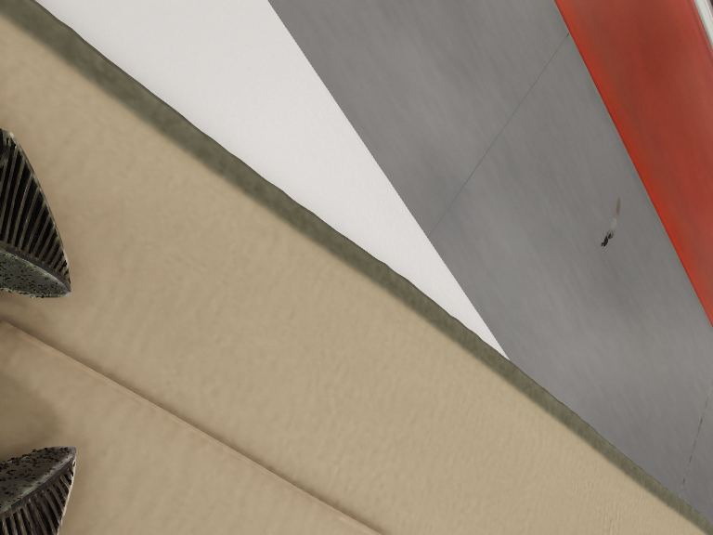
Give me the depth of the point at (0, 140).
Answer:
6 in.
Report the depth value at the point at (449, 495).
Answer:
12 in.
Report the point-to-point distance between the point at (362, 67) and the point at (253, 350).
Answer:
49 in.
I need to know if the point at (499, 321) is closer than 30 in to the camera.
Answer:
No.
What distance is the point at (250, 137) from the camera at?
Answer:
10 in.
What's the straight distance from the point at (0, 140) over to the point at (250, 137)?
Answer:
4 in.
